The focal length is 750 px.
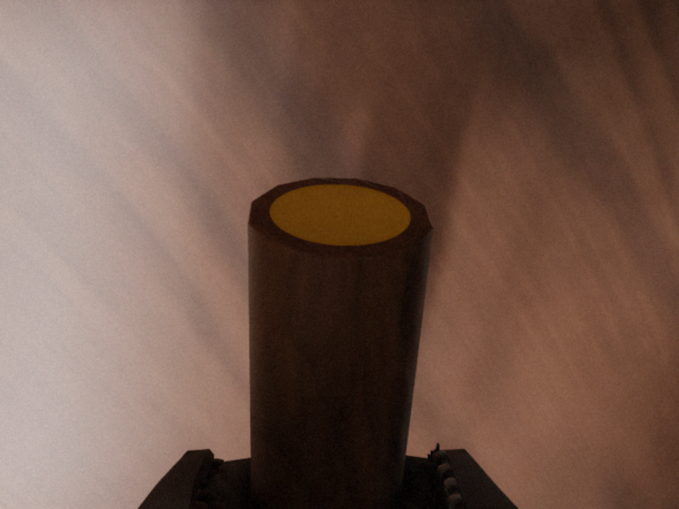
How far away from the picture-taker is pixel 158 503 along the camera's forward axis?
81 mm

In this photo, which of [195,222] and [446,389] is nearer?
[195,222]

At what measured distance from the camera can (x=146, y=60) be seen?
0.135 metres

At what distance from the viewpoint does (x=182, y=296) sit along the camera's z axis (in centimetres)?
15.4

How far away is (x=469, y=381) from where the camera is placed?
6.79 inches

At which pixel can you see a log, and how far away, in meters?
(362, 353), 0.071 meters

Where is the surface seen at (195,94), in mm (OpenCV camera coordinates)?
(-27, -30, 138)

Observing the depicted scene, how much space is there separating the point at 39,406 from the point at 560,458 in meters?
0.123

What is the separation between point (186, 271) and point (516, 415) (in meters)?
0.086

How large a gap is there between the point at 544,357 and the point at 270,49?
0.093 m

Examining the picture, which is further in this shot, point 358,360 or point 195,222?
point 195,222

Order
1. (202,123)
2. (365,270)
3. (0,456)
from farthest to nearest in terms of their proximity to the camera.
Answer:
(0,456)
(202,123)
(365,270)

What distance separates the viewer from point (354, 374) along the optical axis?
7.3 centimetres

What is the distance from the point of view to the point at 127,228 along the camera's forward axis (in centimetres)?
14.7

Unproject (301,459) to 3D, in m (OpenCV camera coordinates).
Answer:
(-0.004, 0.022, 0.078)

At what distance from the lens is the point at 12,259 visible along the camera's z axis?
14.6cm

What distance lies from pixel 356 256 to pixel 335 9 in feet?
0.271

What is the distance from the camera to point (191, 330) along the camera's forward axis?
6.19 inches
